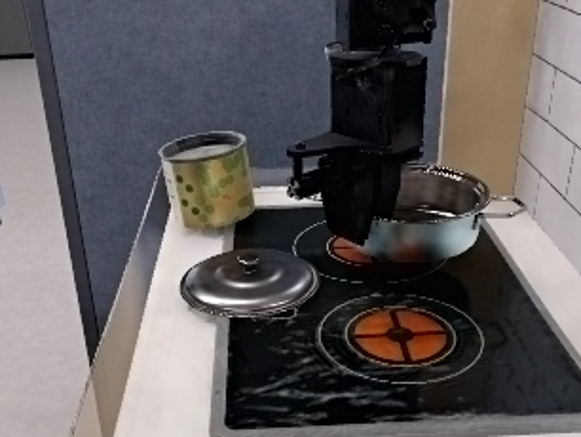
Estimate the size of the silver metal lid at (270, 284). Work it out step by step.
Actual size ≈ 9.0 cm
Opposite edges: (180, 284), (320, 284)
Apparent size = 320 - 180 = 140 px
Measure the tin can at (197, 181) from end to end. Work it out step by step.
Actual size ≈ 6.3 cm
Opposite edges: (167, 186), (250, 174)
Apparent size = √((250 - 167)² + (186 - 174)²) = 84 px
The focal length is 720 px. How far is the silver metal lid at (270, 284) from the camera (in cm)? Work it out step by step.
Depth = focal length · actual size / apparent size = 720 · 9.0 / 140 = 46.3 cm
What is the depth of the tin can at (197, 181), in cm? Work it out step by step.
Depth = focal length · actual size / apparent size = 720 · 6.3 / 84 = 54.0 cm
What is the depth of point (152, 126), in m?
0.742
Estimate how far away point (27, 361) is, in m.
1.616
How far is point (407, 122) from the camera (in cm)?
37.3
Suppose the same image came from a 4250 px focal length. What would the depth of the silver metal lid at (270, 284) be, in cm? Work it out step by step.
Depth = focal length · actual size / apparent size = 4250 · 9.0 / 140 = 273.2 cm
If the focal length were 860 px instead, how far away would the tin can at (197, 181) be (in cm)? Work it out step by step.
Depth = focal length · actual size / apparent size = 860 · 6.3 / 84 = 64.5 cm
